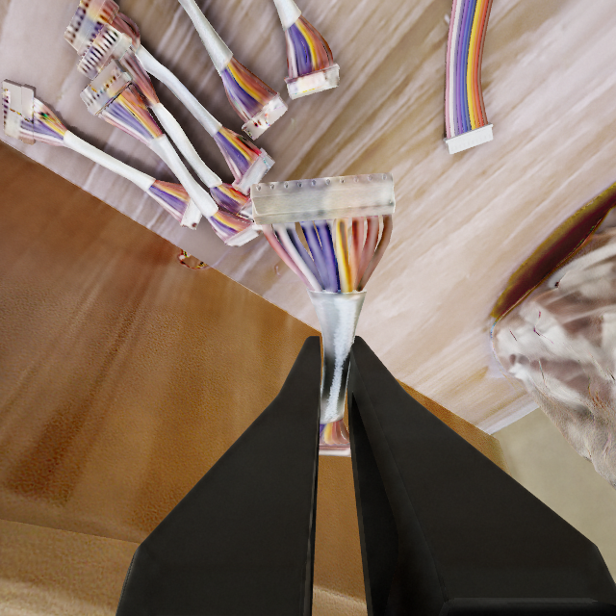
<question>Forward distance along the approach axis, fingertips to the multicolored wire connector at (465, 95), in centimetres?</question>
<answer>about 14.0 centimetres</answer>
<question>Is the closest approach of the TCP's axis to the multicolored wire connector at (465, 95) within 3.3 centimetres? True or false?</question>
<answer>false</answer>
